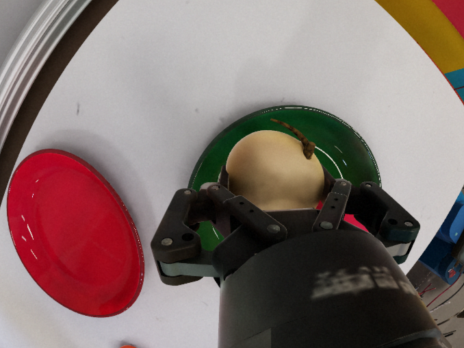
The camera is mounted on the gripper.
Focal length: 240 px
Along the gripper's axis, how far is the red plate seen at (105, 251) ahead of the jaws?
2.7 centimetres
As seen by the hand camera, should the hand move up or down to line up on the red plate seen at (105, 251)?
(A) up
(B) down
(B)
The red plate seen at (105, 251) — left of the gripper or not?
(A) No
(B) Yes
(B)
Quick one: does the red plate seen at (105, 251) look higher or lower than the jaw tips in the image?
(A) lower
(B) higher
(A)
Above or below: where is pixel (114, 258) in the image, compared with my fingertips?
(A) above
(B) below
(B)
